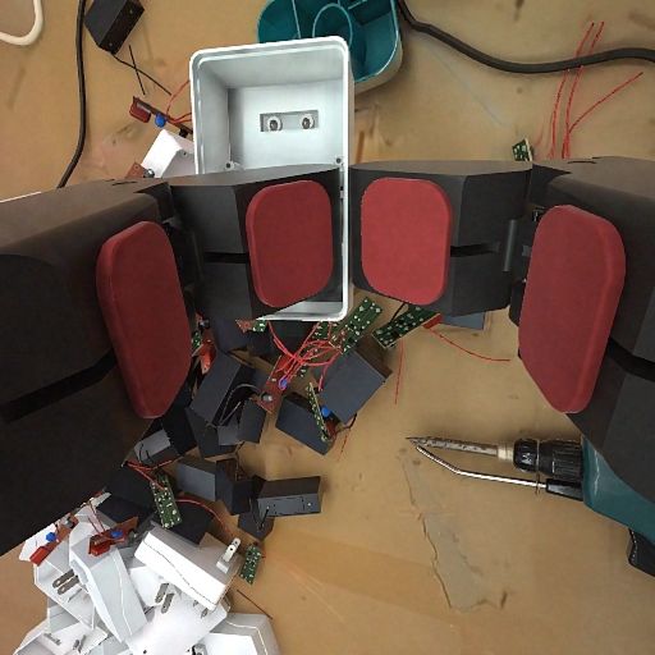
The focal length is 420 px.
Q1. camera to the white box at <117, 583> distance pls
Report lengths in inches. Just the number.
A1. 14.3

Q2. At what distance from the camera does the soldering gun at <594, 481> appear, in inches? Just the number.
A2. 9.2

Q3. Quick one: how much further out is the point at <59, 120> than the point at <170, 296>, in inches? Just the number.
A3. 12.8

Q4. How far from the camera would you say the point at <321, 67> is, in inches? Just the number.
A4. 5.5

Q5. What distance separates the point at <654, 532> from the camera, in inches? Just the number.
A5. 9.0

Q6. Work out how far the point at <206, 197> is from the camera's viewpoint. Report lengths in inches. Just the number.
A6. 4.2

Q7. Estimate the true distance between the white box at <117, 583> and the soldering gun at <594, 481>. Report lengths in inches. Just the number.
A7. 15.0

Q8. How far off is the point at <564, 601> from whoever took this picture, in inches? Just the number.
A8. 11.1

